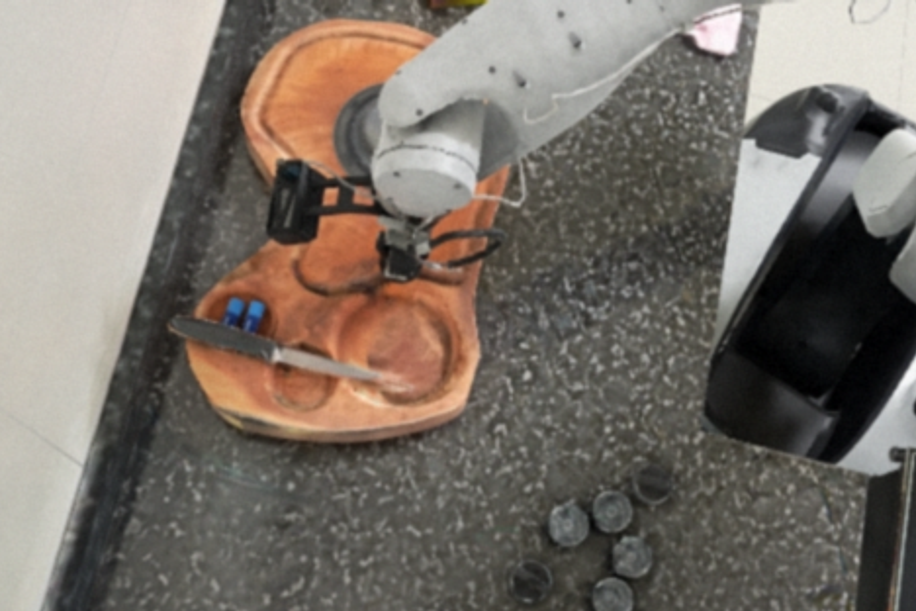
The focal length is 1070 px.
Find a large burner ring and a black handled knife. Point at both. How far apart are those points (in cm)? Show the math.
Large burner ring: at (357, 102), depth ≈ 114.0 cm
Black handled knife: at (249, 345), depth ≈ 104.2 cm
Gap in the image plane ≈ 27.2 cm
Depth gap = 114.0 - 104.2 = 9.8 cm
Distance = √(gap in the image plane² + depth gap²) = √(27.2² + 9.8²) = 28.9 cm
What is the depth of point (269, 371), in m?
1.055
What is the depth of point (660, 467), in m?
1.141
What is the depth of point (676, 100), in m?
1.280
